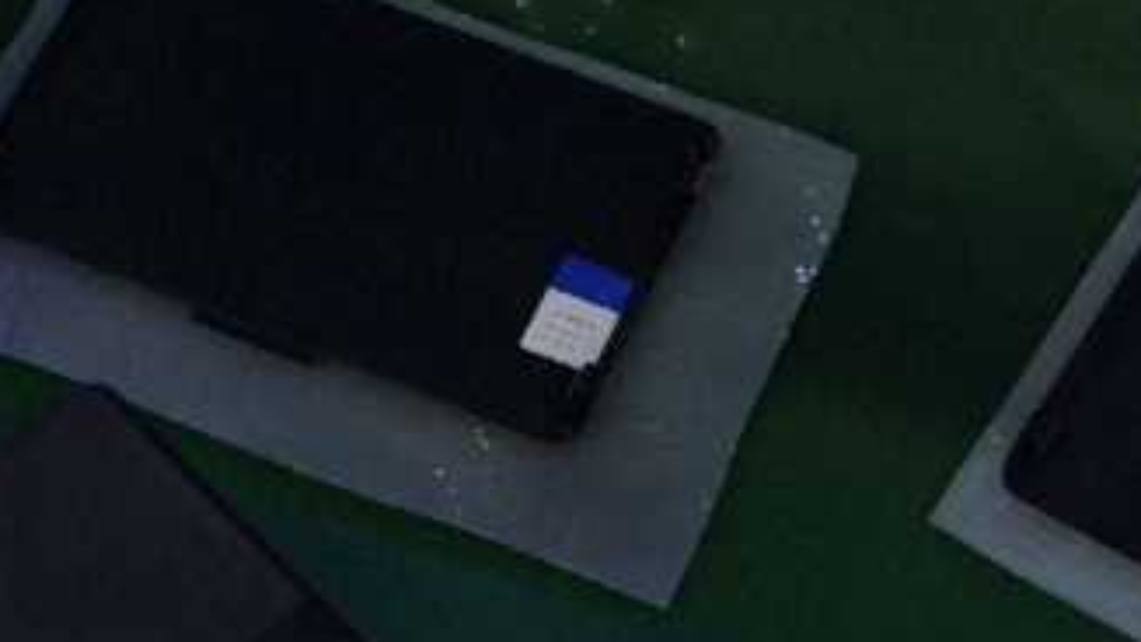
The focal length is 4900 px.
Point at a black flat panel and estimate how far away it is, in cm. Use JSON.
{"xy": [556, 239], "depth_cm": 242.6}
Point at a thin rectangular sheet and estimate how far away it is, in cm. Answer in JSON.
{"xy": [717, 350], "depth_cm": 239.9}
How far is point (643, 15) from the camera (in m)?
2.511
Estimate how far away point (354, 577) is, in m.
2.339
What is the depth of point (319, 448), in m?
2.373
